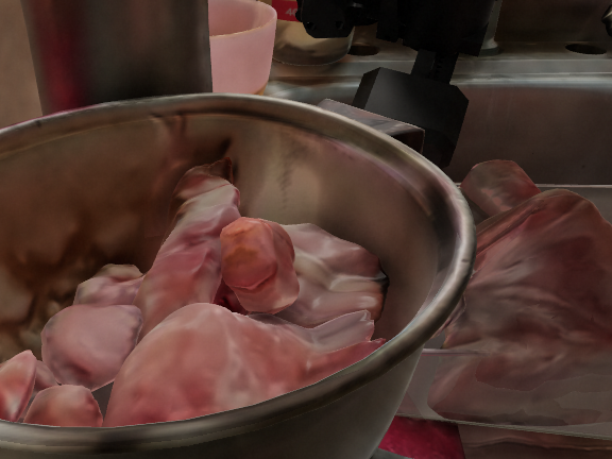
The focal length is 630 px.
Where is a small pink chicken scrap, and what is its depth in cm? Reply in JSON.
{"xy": [244, 253], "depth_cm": 18.7}
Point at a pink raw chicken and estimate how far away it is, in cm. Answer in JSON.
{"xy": [532, 284], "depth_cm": 31.9}
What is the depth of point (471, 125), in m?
0.531
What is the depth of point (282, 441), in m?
0.129
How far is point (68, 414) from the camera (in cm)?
17.0
